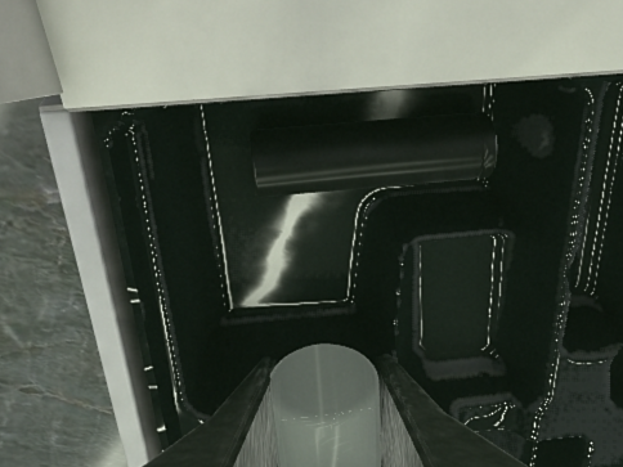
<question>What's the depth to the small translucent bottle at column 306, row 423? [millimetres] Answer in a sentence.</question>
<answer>The range from the camera to the small translucent bottle at column 306, row 423 is 117 millimetres.</answer>
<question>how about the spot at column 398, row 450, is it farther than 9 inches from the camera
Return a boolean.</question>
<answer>false</answer>
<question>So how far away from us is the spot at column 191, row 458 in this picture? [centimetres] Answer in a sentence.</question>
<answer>The estimated depth of the spot at column 191, row 458 from the camera is 8.9 centimetres.</answer>
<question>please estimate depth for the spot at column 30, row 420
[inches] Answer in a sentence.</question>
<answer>The depth of the spot at column 30, row 420 is 10.1 inches.</answer>
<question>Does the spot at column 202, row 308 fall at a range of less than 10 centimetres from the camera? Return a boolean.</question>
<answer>false</answer>
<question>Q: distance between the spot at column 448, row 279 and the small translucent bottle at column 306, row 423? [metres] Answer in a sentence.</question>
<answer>Measured point to point, the spot at column 448, row 279 and the small translucent bottle at column 306, row 423 are 0.099 metres apart.</answer>
